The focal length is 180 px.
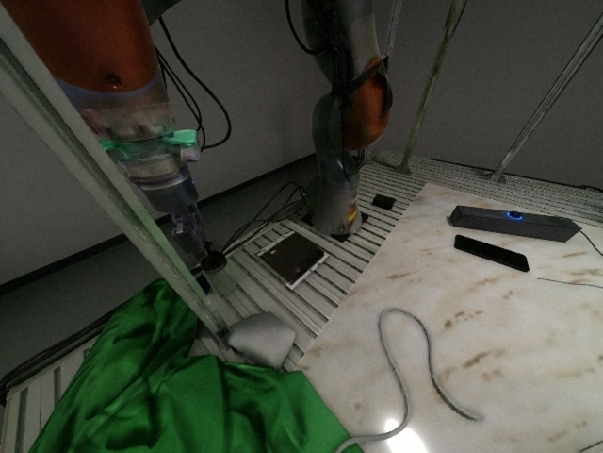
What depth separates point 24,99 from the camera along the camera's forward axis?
12.6 cm

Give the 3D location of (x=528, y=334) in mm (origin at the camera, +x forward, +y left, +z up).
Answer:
(390, -488, -232)

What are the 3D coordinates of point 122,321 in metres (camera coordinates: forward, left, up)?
(0.378, 0.375, -0.198)

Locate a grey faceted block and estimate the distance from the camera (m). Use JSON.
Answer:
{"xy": [274, 346], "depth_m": 0.373}

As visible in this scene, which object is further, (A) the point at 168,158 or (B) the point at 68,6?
(A) the point at 168,158

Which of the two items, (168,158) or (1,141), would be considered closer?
(168,158)

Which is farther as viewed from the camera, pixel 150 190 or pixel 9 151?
pixel 9 151

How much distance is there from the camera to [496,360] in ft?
1.174

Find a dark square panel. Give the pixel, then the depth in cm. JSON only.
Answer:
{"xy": [297, 252], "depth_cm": 58.3}

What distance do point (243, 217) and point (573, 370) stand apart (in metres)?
2.079

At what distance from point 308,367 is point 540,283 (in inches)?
25.35

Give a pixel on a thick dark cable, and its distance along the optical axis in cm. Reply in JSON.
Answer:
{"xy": [86, 332], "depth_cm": 42.3}

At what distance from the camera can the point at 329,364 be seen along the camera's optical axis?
36.1 centimetres

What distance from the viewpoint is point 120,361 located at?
334 millimetres

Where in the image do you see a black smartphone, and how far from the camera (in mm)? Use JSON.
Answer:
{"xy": [487, 254], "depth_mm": 548}

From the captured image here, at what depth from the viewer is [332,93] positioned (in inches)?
15.44

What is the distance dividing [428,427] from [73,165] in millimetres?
568

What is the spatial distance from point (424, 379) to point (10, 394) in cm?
78.9

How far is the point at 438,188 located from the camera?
883 millimetres

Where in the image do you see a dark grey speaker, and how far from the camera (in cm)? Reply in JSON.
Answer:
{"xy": [545, 223], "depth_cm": 57.3}

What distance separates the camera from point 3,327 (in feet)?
3.889

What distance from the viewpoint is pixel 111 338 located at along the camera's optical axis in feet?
1.159
